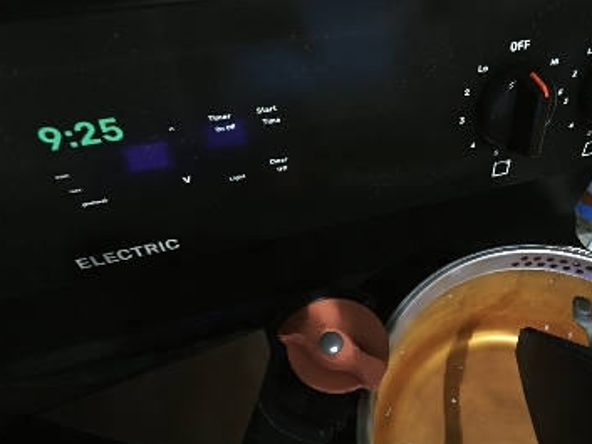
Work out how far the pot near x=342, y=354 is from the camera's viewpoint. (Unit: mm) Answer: 232 mm
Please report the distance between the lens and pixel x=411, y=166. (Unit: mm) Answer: 280 mm
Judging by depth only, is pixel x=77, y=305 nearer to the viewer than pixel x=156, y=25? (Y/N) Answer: N
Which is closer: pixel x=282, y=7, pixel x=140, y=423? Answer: pixel x=140, y=423
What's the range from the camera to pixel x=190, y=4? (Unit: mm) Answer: 219 mm
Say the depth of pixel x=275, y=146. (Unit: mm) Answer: 260 mm
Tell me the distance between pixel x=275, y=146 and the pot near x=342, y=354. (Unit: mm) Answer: 116 mm
